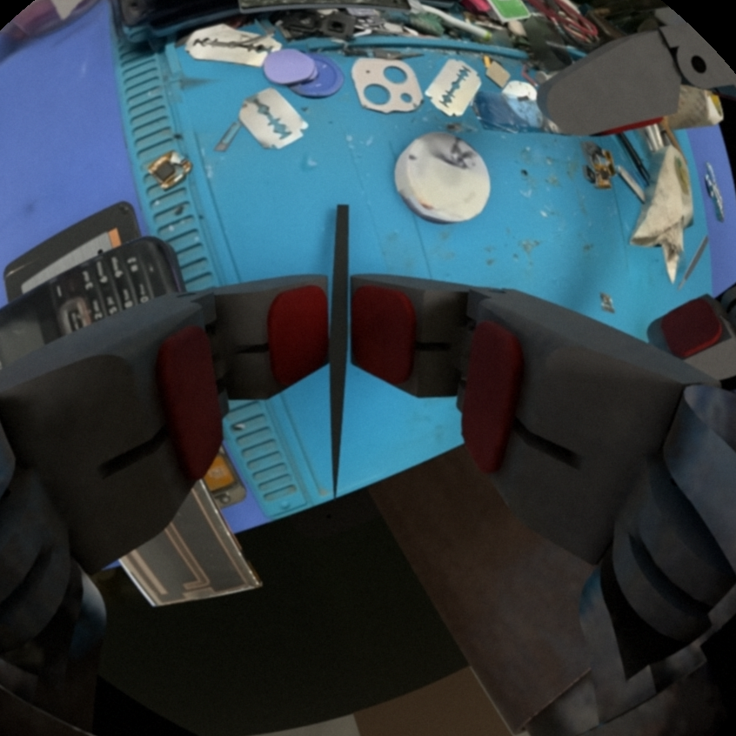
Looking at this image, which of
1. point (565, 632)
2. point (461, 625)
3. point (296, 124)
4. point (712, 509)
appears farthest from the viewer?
point (461, 625)

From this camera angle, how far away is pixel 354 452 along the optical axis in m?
0.175

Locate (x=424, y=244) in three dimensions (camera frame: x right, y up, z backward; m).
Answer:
(0.028, 0.061, -0.162)

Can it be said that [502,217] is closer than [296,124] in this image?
No

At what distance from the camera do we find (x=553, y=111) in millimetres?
75

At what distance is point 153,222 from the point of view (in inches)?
4.83

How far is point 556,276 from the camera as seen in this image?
19.1 cm

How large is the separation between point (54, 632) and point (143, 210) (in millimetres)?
155

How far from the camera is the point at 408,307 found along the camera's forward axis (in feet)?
0.327

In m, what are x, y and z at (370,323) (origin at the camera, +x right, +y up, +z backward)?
(0.001, 0.015, -0.115)

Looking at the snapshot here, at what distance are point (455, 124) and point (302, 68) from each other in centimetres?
8.4

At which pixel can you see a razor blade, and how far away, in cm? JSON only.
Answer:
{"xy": [262, 109], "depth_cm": 12.3}

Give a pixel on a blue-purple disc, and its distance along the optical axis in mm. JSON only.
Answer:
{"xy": [321, 83], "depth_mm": 127}

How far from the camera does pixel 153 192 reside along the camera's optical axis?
0.119 m

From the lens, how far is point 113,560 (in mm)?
44

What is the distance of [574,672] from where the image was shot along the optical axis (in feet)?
0.411

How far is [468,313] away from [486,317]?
0.022m

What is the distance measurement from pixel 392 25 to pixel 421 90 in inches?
1.84

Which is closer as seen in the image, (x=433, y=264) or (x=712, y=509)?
(x=712, y=509)
